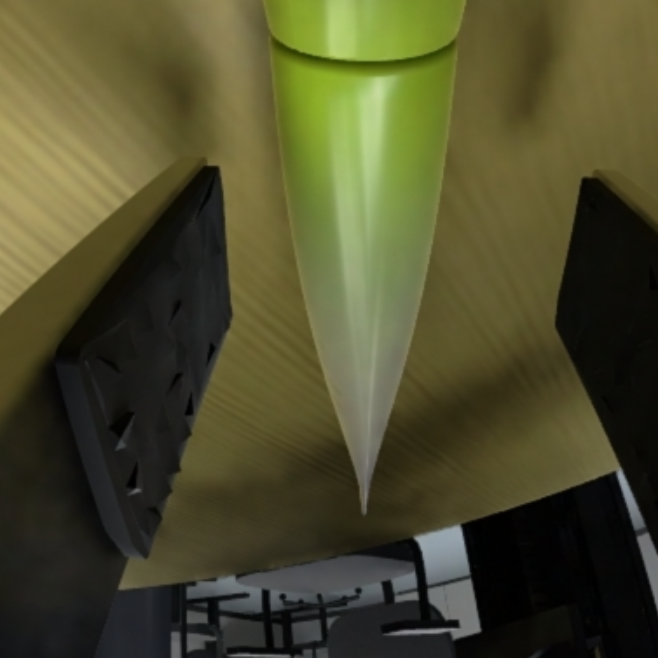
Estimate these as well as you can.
I want the one farther from the camera, the spot at pixel (362, 236) or the spot at pixel (559, 442).
A: the spot at pixel (559, 442)
B: the spot at pixel (362, 236)
A
Range to the spot at pixel (219, 534)?
A: 11 inches
B: 18 inches
A
Would the green-white tube at (360, 264) be more than 5 inches from the camera in this shot?
A: No
B: Yes
A
What's the camera-distance offset of the spot at pixel (414, 554) beyond the spot at pixel (550, 182)?
A: 54 inches
B: 31 inches
C: 10 inches
D: 17 inches
A
